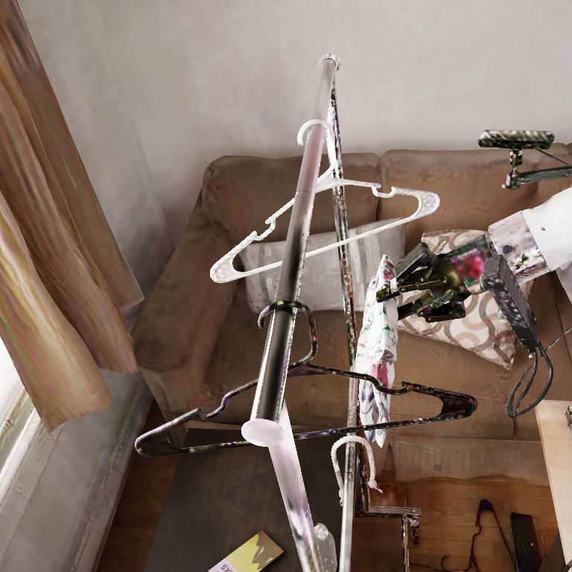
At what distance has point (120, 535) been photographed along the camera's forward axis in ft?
7.21

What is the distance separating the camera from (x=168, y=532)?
1.70 m

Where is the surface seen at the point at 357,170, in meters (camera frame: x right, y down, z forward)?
(0.274, -0.441, 2.279)

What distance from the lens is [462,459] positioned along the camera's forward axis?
208.8 centimetres

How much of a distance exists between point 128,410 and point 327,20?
171.9 cm

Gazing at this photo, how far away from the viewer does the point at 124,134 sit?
99.45 inches

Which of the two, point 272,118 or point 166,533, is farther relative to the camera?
point 272,118

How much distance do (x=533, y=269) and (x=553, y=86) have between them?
1891mm

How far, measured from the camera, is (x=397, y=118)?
8.203ft

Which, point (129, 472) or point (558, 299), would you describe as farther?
point (129, 472)

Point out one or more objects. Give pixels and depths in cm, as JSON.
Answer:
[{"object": "white rope", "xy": [352, 438], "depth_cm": 135.6}, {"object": "black hanger", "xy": [458, 408], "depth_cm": 71.7}, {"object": "clothes rack", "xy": [273, 424], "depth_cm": 48.4}]

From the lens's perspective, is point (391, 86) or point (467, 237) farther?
point (391, 86)

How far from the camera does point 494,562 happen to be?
77.12 inches

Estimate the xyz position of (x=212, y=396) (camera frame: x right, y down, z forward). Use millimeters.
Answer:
(-252, 380, 2055)

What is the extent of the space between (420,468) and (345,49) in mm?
1607

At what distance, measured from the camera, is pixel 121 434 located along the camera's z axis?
2.36 m

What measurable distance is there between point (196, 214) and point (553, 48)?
4.928 feet

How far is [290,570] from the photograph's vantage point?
157.7 centimetres
